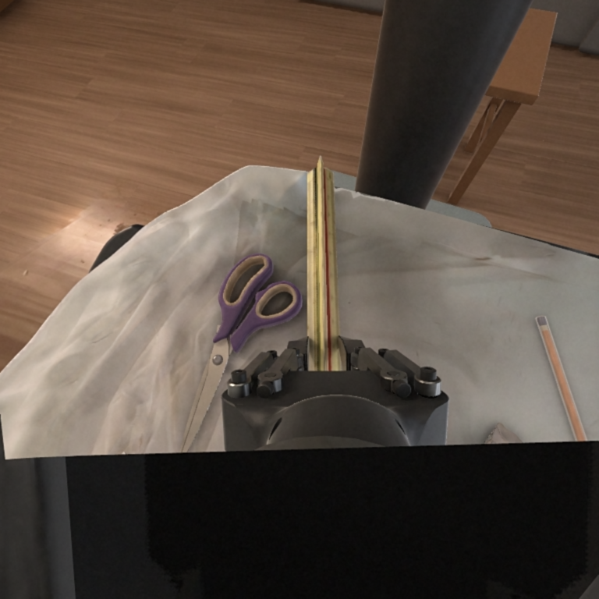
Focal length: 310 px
Camera-to-yellow triangular ruler at pixel <327, 312> range? No need to be exact.
24 cm.
distance camera the spot at <285, 136>
No need to be exact.
136 cm.
Which one is less deep in the scene, the spot at <320, 430> or the purple handled scissors at pixel <215, 361>?
The spot at <320, 430>.
If you stretched a string from the purple handled scissors at pixel <215, 361> straight to the yellow triangular ruler at pixel <327, 312>, how long would it be? No need to be exact.
11 cm.
How much is the distance from the wooden stool at pixel <517, 86> to the orange pencil at pixel <561, 384>? No need to be exact.
85 cm.
Distance between the spot at <264, 381> and the spot at <231, 292> please
No need to be exact.
19 cm.
Give the 3D distance separating the spot at <259, 136> and the spot at <285, 136>. No need to be exact.
11 cm.
need distance the spot at <112, 201> to the spot at <457, 12>
No need to be exact.
138 cm.
